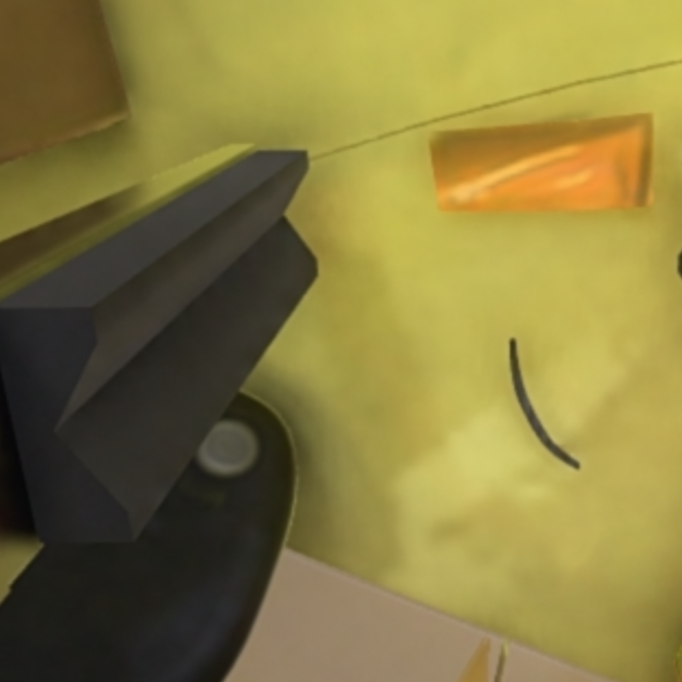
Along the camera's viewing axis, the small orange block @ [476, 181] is 13.8 cm out.
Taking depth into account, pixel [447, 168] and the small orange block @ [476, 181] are 0.5 cm apart.
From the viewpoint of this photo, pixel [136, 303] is 7.0 cm away.
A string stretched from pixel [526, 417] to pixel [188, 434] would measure 8.9 cm.
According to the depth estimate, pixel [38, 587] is 14.3 cm from the camera.
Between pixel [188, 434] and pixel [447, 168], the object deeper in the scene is pixel [447, 168].
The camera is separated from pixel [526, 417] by 15.5 cm.
